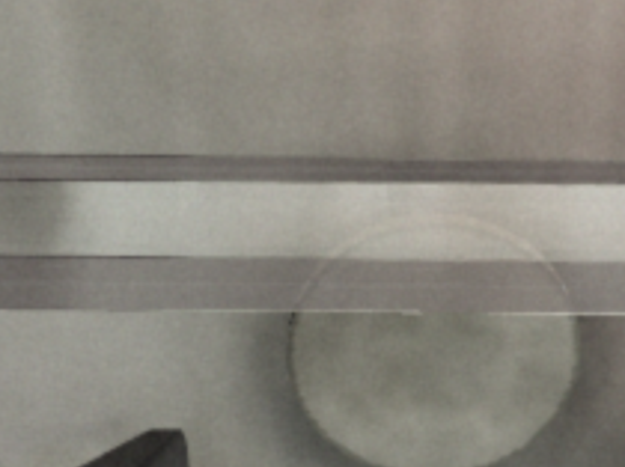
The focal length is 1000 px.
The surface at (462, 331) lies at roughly 80 mm from the camera.
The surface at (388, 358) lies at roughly 81 mm from the camera.
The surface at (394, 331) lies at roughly 80 mm from the camera.
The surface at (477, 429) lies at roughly 83 mm from the camera.
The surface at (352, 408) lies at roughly 83 mm from the camera.
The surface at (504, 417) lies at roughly 82 mm from the camera.
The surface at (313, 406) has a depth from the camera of 83 mm.
